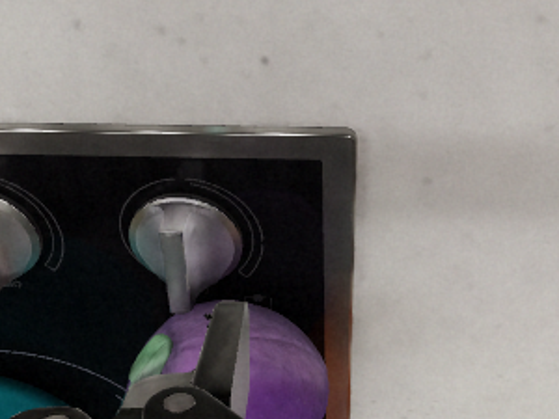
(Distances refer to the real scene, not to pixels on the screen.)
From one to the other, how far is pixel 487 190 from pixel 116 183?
0.128m

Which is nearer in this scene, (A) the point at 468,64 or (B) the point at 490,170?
(A) the point at 468,64

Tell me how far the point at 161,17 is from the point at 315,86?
0.170ft

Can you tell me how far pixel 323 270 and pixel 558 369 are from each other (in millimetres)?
110

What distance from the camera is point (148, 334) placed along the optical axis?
0.984 feet

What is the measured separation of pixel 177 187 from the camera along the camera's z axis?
25.1 cm

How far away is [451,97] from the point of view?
0.739 ft

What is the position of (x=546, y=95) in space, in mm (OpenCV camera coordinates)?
(83, -35, 222)

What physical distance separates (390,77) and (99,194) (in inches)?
4.31

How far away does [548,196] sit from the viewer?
0.804 ft

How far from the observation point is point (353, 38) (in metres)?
0.216

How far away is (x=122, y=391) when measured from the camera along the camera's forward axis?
1.068 feet

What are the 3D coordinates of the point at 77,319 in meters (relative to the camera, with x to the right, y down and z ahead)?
(-0.083, 0.045, 0.298)

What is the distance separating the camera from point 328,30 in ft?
0.706

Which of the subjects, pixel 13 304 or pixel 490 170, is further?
pixel 13 304

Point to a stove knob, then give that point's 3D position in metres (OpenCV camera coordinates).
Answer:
(185, 257), at (-0.031, 0.016, 0.243)

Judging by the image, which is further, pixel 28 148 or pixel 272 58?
pixel 28 148

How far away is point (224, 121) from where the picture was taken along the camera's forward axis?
23.8cm
